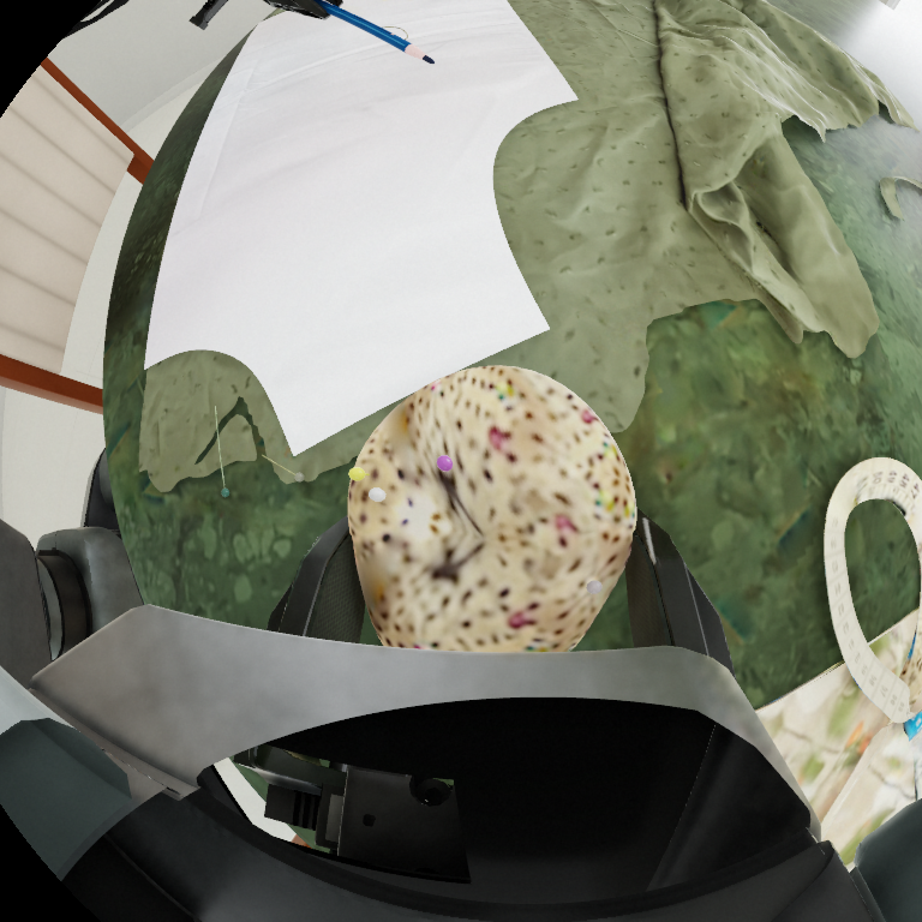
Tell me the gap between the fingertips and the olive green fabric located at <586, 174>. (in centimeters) 16.8 cm.
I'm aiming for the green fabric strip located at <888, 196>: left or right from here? Right.
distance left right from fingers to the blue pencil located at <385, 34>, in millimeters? Left by 69 mm.
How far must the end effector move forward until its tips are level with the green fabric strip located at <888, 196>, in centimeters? 16.7 cm.
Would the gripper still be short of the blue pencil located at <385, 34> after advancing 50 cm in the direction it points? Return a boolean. False
